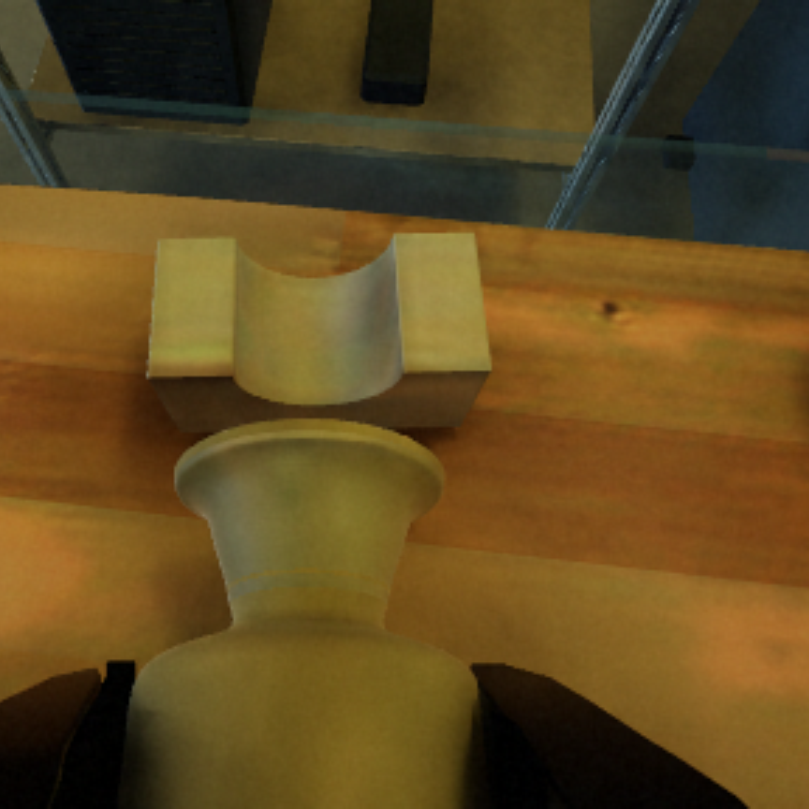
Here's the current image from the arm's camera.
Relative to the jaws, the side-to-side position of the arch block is 1.2cm right.
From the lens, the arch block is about 13.5cm away.
